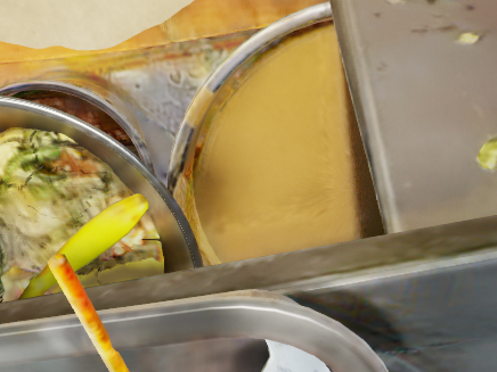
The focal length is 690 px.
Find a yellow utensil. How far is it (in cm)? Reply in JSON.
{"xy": [78, 254], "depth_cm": 51.1}
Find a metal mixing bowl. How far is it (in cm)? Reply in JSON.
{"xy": [27, 115], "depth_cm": 47.3}
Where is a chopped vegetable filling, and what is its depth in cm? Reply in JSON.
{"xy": [40, 233], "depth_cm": 52.5}
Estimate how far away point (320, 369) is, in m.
0.197
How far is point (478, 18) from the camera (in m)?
0.396
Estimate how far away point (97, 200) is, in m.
0.521
